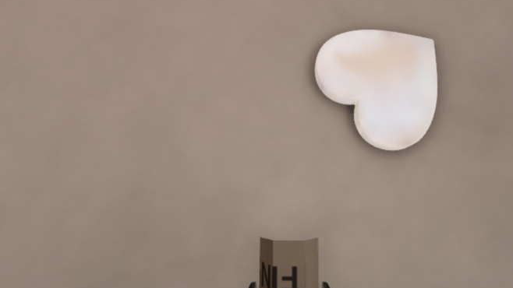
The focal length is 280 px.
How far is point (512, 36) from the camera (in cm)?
20.0
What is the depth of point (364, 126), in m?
0.181
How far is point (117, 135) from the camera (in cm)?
19.0
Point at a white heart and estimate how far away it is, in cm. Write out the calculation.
Pixel: (395, 66)
Opposite edges: (321, 89), (437, 89)
Apparent size = 437 − 321 = 116 px
Real size ≈ 7.6 cm
Distance = focal length × real size ÷ apparent size = 280 × 7.6 ÷ 116 = 18.3 cm
